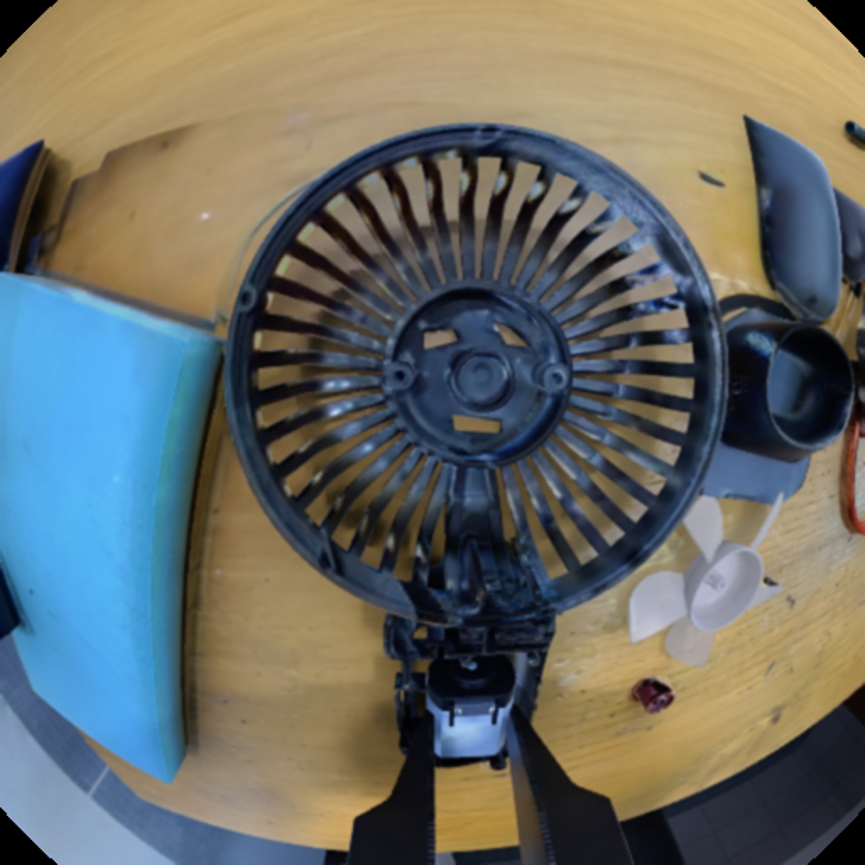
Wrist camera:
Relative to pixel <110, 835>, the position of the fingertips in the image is higher.
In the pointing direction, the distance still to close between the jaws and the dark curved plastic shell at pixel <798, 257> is 0.006m.
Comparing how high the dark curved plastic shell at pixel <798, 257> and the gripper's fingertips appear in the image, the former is higher.
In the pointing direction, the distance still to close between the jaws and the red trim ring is 0.008m.
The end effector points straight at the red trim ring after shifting 0.151m to the right and 0.028m up.
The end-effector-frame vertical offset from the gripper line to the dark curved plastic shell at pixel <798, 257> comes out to 0.111m up.
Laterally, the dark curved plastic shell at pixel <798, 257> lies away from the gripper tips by 0.085m to the right.
